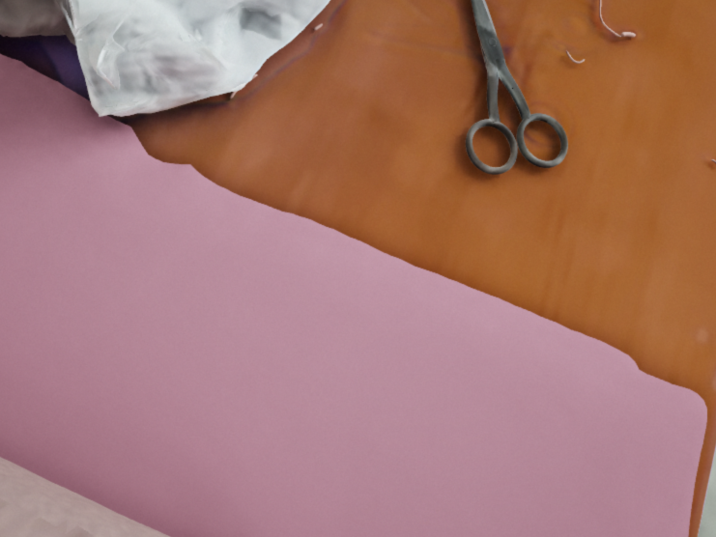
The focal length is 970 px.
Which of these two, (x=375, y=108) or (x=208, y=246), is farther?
(x=375, y=108)

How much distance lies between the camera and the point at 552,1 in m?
0.469

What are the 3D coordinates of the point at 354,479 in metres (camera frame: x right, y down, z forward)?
(-0.002, 0.080, 0.374)

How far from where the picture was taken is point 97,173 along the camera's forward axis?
39.2 cm

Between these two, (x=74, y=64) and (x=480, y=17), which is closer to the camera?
(x=74, y=64)

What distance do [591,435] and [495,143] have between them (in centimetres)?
13.4

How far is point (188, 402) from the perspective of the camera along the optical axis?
37.1 centimetres

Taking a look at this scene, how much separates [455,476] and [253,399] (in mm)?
83

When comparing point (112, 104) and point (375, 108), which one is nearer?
point (112, 104)

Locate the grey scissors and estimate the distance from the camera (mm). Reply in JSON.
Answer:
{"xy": [485, 27], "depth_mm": 451}

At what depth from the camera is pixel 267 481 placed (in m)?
0.368

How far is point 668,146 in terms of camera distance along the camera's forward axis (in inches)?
17.91

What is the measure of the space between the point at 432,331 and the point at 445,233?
0.158 feet

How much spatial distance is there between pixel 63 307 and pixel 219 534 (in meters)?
0.105

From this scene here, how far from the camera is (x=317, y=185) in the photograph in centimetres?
41.8

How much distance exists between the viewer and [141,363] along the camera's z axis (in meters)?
0.372

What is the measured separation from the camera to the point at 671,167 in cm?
45.2

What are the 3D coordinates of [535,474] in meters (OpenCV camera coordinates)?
(0.069, 0.080, 0.387)
